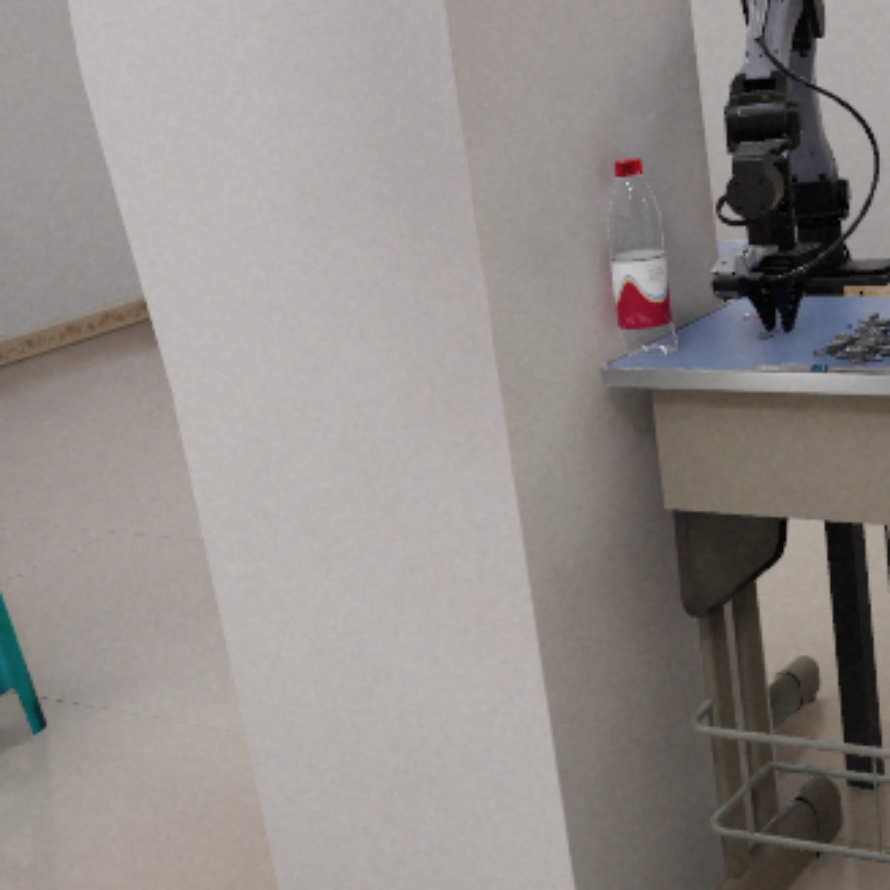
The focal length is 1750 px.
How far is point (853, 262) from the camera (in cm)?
240.5
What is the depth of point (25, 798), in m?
2.885
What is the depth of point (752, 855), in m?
2.257
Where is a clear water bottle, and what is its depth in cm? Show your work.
Position in the image: (638, 306)
Edge pixels: (627, 177), (650, 356)
Size in pixels = √((650 - 627)² + (356 - 177)²) = 180 px
Real size ≈ 20.9 cm
Distance from the camera = focal length · real size / size in pixels = 1750 · 20.9 / 180 = 203.2 cm
